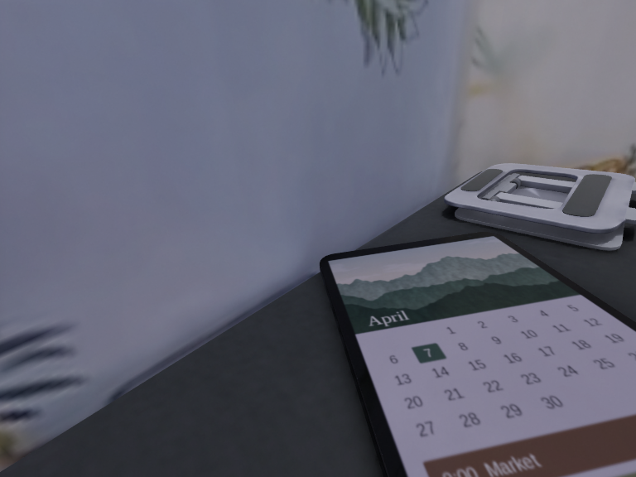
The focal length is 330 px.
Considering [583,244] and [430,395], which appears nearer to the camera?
[430,395]

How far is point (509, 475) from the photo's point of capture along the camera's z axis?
0.098 metres

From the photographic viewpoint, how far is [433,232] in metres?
0.259

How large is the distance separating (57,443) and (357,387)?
119mm

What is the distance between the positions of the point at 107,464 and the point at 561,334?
7.52 inches

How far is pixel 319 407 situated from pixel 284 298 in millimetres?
76

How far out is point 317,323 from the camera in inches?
6.90

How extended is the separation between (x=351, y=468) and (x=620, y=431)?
0.089 metres

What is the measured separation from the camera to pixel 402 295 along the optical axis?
18.0cm

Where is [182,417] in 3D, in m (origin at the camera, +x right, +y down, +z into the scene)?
(-0.055, 0.073, 0.132)

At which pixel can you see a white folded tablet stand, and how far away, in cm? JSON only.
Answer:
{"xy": [557, 215], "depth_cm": 23.0}

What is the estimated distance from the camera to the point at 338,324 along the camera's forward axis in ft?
0.540

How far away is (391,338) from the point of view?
0.152m

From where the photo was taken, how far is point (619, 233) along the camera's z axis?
0.744 ft

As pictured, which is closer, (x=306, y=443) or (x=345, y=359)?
(x=306, y=443)

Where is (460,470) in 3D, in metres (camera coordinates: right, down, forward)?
(0.044, 0.072, 0.101)

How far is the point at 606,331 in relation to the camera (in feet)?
0.477

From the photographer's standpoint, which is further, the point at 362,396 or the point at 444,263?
the point at 444,263
